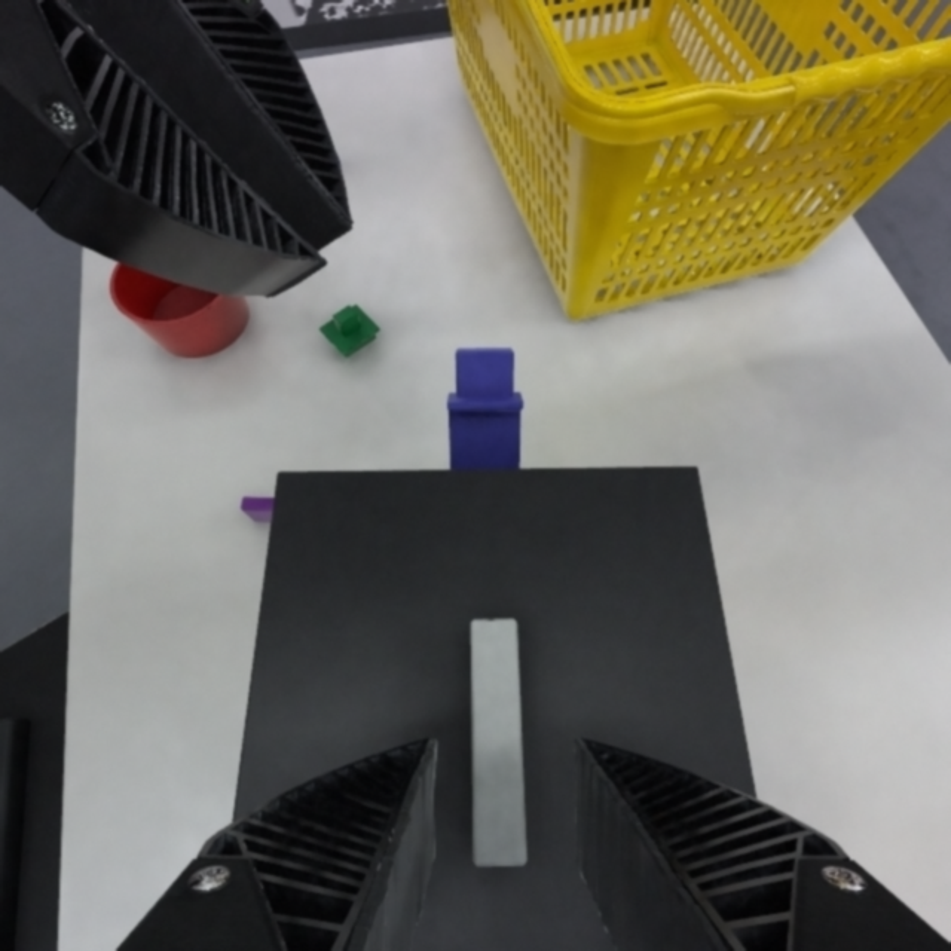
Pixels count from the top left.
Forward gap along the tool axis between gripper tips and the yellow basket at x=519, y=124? 8.6in
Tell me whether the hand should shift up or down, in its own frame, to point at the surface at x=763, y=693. down
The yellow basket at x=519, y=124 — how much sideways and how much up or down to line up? right 0.9in, up 12.6in
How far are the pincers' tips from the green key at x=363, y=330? 13.1in
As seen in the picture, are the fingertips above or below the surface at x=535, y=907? above
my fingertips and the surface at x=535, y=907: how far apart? 1.5in
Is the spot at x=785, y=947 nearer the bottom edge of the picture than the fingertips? yes
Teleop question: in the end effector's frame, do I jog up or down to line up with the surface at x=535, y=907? down
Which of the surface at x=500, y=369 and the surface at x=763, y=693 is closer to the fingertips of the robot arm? the surface at x=500, y=369
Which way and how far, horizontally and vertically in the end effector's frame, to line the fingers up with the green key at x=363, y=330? left 3.3in, up 7.8in
